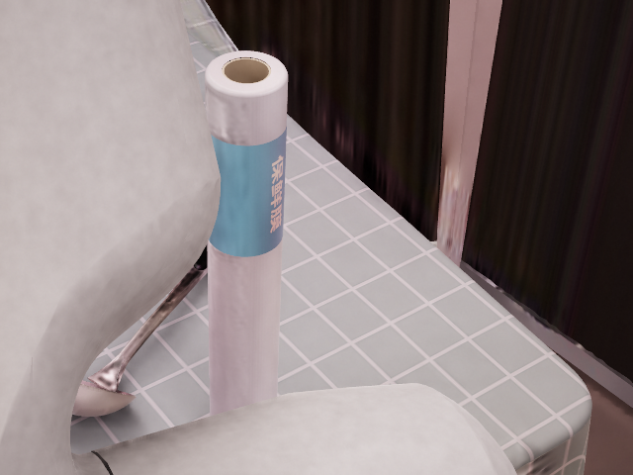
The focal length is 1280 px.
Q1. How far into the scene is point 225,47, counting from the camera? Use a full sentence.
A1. Point 225,47 has a depth from the camera of 130.9 cm.

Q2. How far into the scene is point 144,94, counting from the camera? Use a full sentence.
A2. Point 144,94 has a depth from the camera of 34.2 cm.

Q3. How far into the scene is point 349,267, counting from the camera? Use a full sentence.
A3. Point 349,267 has a depth from the camera of 103.5 cm.

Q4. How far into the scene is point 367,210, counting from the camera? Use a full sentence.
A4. Point 367,210 has a depth from the camera of 109.3 cm.

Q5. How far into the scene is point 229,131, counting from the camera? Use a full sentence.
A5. Point 229,131 has a depth from the camera of 70.3 cm.

